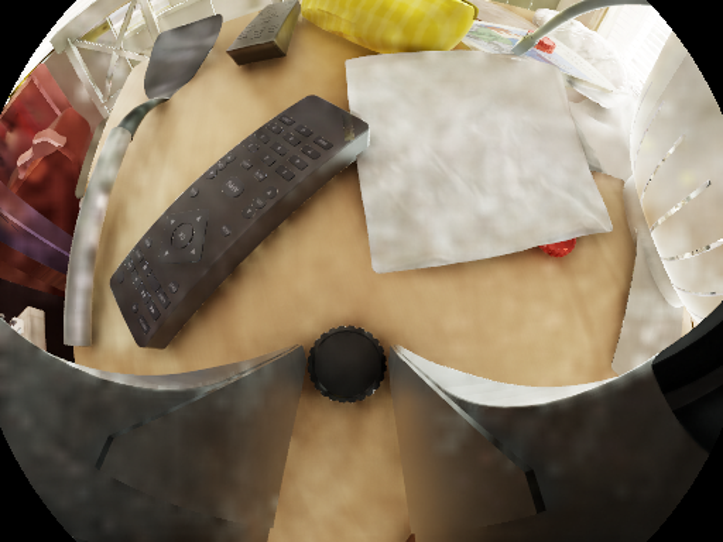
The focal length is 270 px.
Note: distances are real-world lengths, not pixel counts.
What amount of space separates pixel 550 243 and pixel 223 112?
23.2cm

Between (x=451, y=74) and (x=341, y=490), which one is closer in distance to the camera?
(x=341, y=490)

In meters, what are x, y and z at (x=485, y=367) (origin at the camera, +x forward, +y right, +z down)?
(0.111, 0.057, 0.044)

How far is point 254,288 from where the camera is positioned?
12.1 cm

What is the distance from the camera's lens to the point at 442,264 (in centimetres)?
12.2

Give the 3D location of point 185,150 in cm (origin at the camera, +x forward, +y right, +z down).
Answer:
(15.0, -12.3, -8.5)

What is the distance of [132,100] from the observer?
0.595 feet

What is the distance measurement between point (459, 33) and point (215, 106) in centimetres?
18.8

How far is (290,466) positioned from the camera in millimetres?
97

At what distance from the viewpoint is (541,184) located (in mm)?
128

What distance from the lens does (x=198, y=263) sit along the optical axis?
10.5cm

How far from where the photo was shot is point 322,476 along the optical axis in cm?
9.6

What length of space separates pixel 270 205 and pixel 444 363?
10.4cm

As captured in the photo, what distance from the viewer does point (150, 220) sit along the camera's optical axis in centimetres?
13.3

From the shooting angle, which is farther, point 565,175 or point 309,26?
point 309,26

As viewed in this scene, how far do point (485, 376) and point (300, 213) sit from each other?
119mm

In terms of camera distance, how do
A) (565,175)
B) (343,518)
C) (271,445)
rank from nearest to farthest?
(271,445) → (343,518) → (565,175)
